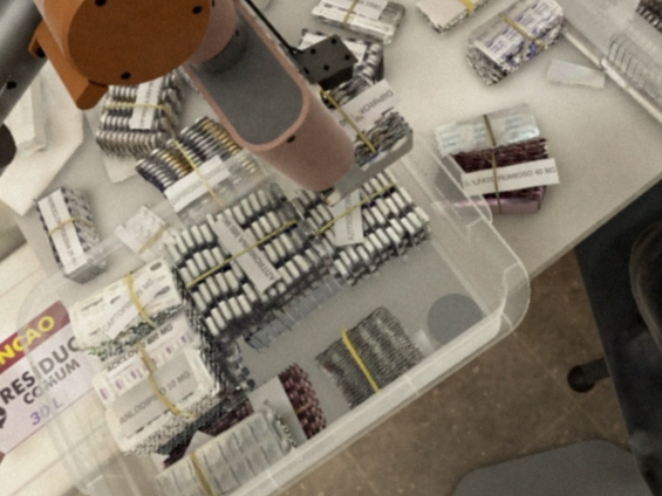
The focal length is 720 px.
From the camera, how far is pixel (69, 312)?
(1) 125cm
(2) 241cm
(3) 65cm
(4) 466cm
(3)
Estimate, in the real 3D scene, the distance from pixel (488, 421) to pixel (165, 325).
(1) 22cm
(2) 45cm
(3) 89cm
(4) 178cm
(3)
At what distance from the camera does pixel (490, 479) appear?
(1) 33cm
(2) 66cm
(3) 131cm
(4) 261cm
(3)
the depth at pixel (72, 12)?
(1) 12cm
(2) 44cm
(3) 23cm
(3)
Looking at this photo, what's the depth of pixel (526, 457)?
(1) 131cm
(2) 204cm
(1)
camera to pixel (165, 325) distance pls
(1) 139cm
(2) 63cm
(2)
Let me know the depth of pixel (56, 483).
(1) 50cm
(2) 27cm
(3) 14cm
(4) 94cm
(4)
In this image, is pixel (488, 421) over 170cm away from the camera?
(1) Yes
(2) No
(2)
